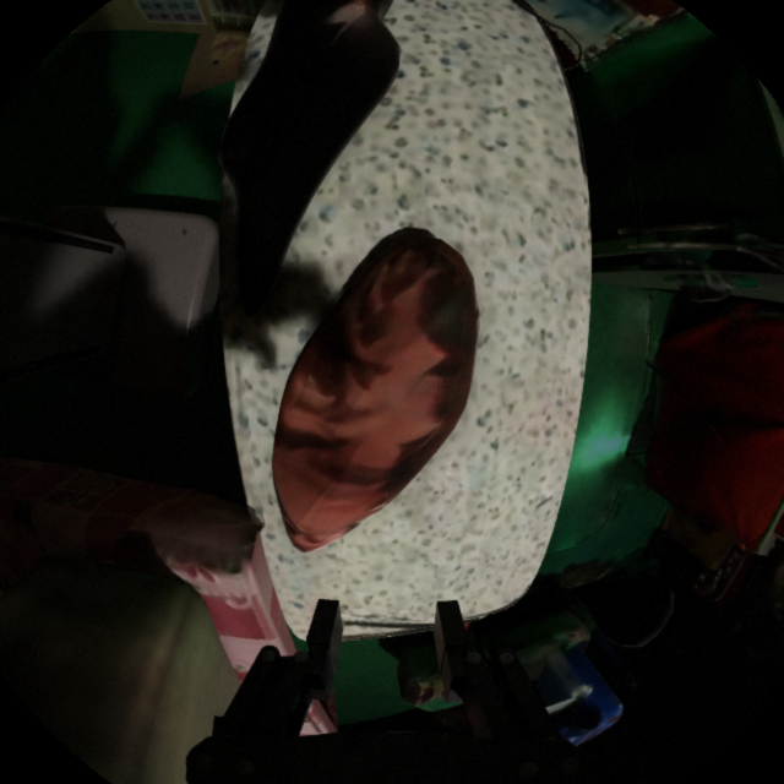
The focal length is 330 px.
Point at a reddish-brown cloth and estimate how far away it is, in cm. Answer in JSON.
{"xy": [366, 353], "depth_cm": 20.3}
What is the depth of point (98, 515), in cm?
20.4
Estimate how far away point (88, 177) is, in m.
0.592
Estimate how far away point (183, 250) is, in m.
0.510
